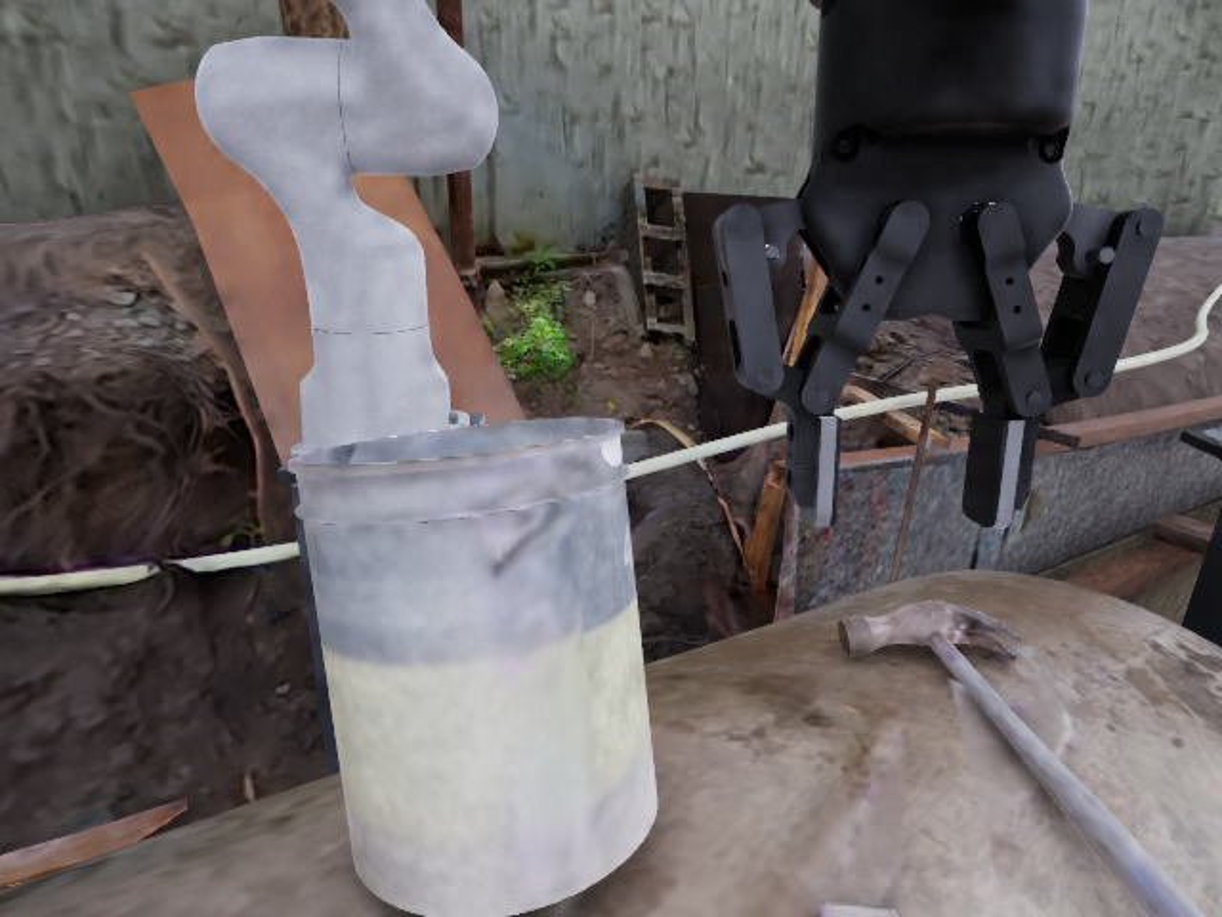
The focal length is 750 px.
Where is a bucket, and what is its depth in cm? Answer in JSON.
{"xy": [522, 698], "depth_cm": 33.4}
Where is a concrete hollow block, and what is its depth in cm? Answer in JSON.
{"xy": [638, 241], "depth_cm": 166.2}
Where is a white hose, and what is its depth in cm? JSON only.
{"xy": [37, 587], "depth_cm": 91.1}
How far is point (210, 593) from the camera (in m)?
0.993
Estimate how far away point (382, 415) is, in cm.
72.0
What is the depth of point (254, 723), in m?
1.018
